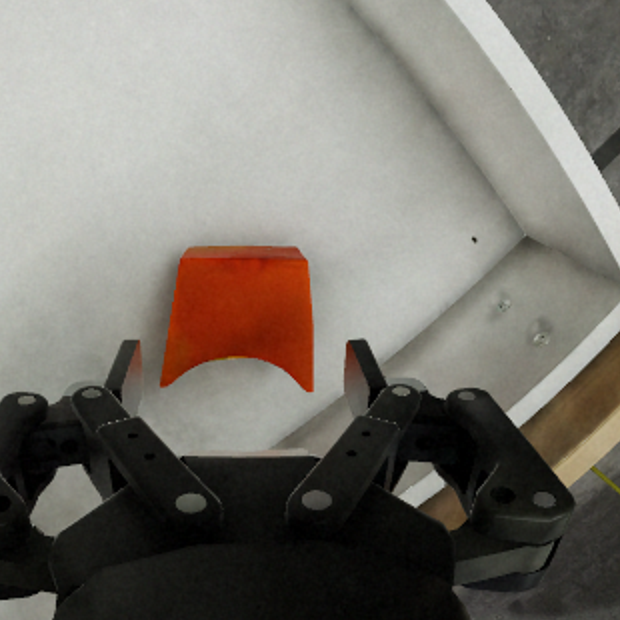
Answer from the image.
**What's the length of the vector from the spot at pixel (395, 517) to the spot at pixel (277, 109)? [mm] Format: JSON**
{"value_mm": 200}

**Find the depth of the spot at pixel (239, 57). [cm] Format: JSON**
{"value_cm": 23.7}

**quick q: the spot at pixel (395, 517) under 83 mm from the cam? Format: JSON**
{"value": false}

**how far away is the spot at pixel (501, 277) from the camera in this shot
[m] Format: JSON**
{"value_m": 0.287}

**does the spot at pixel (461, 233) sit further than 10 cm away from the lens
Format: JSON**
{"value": true}

